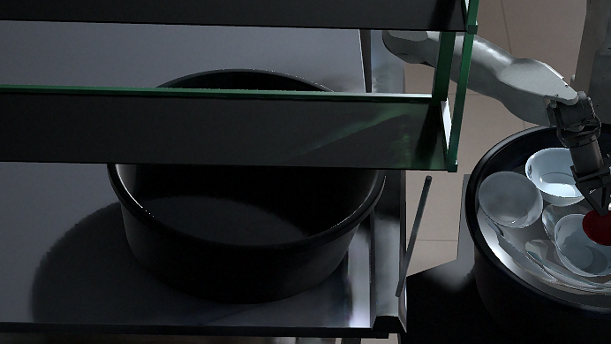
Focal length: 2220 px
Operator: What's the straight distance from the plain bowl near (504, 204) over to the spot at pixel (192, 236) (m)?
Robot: 0.75
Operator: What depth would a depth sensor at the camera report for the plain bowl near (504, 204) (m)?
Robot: 4.60
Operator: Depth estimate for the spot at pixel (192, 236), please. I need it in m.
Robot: 4.19
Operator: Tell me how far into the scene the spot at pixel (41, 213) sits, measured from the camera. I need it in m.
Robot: 4.51
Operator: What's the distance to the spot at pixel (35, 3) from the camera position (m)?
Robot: 3.83
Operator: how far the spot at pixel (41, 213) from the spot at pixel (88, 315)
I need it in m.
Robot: 0.31
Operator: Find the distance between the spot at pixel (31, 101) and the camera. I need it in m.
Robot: 4.13
